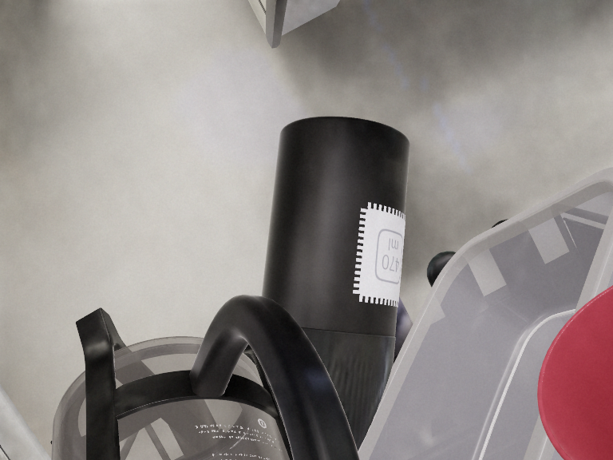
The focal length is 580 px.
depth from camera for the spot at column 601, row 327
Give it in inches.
6.9 inches

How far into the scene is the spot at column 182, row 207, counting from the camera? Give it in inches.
15.6 inches

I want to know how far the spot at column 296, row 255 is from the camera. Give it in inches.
11.5 inches

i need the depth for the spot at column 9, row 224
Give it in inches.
15.4 inches

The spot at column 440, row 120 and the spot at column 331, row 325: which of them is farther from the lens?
the spot at column 440, row 120

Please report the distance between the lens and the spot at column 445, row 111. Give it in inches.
15.7 inches

